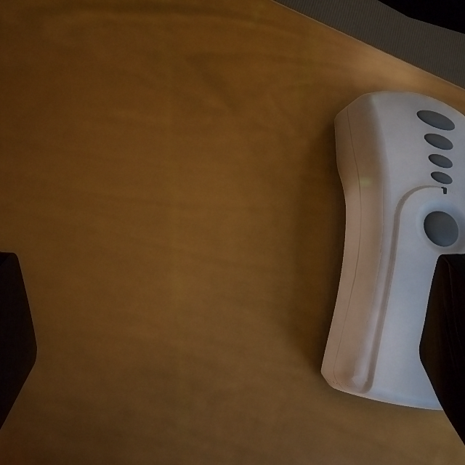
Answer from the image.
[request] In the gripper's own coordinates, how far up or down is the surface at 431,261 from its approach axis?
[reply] For the arm to point straight at the surface at 431,261, its up/down shift in the tool frame is 1.7 inches down.
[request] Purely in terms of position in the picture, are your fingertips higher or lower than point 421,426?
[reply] In the picture, the fingertips appear higher than point 421,426.
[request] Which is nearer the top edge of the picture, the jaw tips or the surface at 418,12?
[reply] The surface at 418,12 is closer to the top edge than the jaw tips.
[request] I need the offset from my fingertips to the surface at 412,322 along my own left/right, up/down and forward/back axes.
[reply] To get to the surface at 412,322: 2.6 inches to the right, 2.4 inches down and 2.8 inches forward.
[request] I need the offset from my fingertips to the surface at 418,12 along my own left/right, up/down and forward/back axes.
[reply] To get to the surface at 418,12: 6.2 inches to the right, 1.2 inches up and 14.9 inches forward.
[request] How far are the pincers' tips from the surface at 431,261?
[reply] The gap is 4.7 inches.
